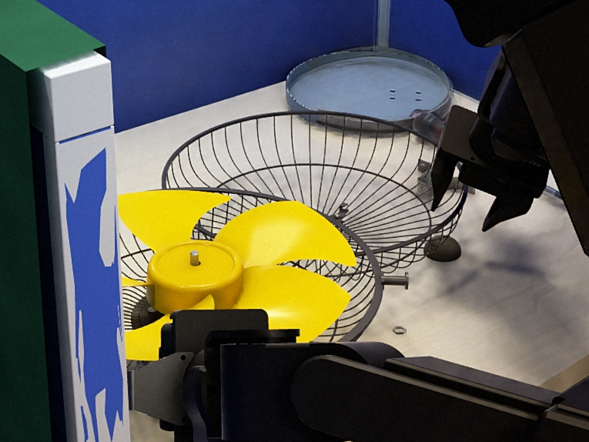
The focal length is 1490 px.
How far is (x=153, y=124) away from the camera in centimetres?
169.0

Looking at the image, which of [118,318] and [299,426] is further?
[299,426]

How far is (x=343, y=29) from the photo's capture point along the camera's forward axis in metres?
1.821

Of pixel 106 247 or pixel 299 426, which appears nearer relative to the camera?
pixel 106 247

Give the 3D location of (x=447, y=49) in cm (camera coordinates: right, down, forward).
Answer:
(18.1, -20.3, 176.7)

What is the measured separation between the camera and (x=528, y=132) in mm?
1225

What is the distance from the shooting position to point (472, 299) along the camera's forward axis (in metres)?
1.385

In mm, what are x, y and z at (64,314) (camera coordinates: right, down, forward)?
(-107, 43, 693)

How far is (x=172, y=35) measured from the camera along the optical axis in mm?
1661

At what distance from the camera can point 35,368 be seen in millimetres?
717

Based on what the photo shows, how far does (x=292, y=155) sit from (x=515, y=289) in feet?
1.111

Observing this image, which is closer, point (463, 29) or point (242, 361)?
point (463, 29)

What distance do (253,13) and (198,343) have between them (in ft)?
2.668

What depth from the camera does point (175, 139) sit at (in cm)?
165.7

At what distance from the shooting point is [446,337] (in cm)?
133.0

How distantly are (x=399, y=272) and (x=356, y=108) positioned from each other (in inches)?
13.90

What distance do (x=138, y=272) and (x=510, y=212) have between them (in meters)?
0.354
